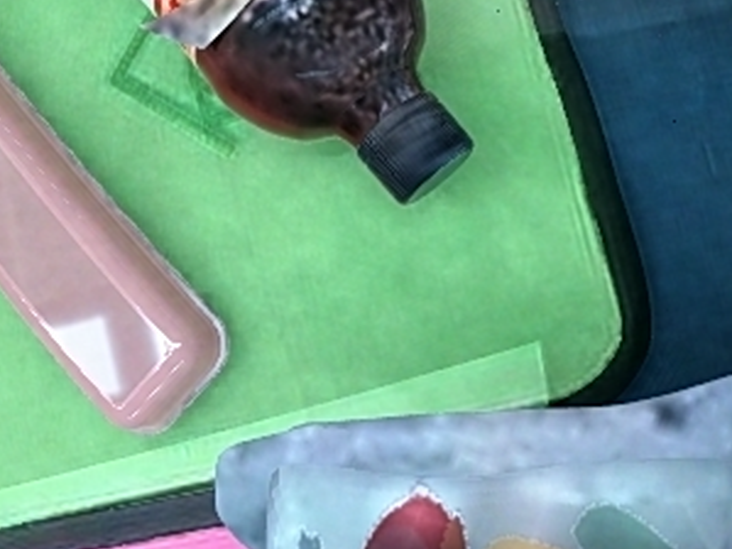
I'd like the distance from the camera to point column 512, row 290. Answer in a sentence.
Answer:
The camera is 10 in from point column 512, row 290.
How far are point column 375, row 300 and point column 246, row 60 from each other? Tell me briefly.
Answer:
Around 4 in.
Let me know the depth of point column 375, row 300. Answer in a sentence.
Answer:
Its depth is about 10 in.
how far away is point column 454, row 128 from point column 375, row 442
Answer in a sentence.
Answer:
That's roughly 4 in.
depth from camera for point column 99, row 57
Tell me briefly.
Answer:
Close to 11 in.
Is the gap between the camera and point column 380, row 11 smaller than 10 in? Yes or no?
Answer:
Yes.
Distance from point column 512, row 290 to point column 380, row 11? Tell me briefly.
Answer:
~4 in
